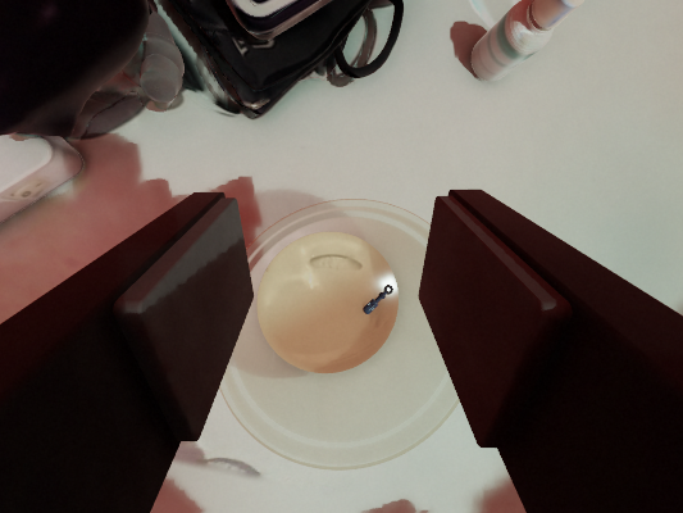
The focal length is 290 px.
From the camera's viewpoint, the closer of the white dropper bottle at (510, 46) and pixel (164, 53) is pixel (164, 53).
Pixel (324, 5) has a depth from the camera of 16 centimetres.
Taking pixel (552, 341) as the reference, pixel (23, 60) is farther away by 6 centimetres.
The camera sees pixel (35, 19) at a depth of 8 centimetres.
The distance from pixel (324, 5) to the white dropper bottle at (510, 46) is 11 centimetres.
